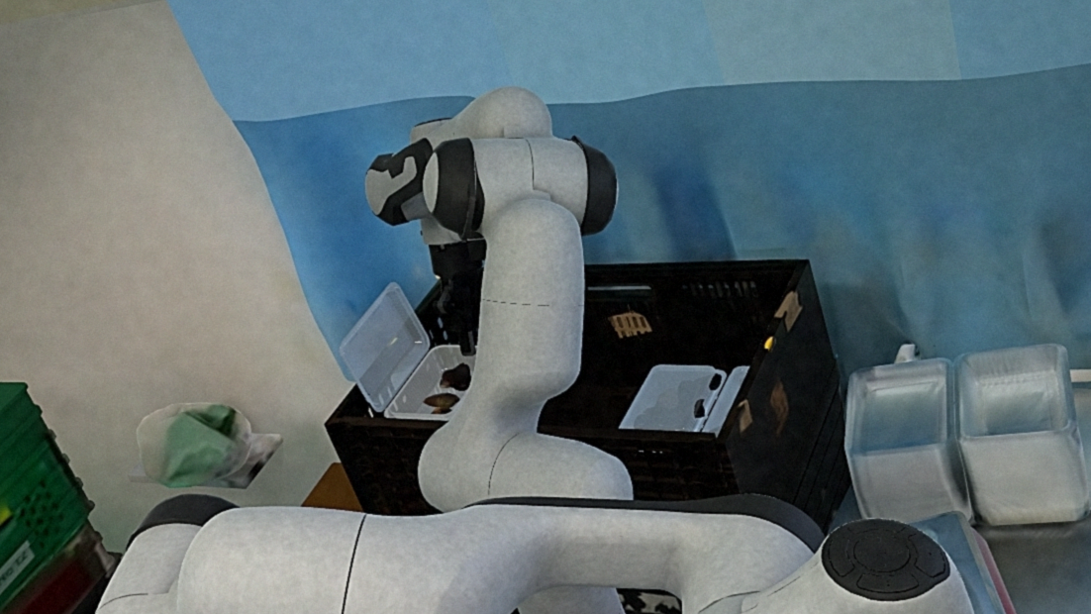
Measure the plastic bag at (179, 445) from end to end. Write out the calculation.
Real size: about 23.4 cm
Edges: (139, 452), (251, 434)
Size in pixels = sqrt((251 - 139)^2 + (452 - 434)^2) = 113 px
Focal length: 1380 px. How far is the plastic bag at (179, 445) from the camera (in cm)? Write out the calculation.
Depth = focal length * real size / size in pixels = 1380 * 23.4 / 113 = 285.8 cm
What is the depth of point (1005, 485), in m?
1.602
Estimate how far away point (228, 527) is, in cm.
85.9
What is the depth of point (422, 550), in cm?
84.9
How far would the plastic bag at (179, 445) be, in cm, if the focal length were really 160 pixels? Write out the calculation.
Depth = focal length * real size / size in pixels = 160 * 23.4 / 113 = 33.1 cm
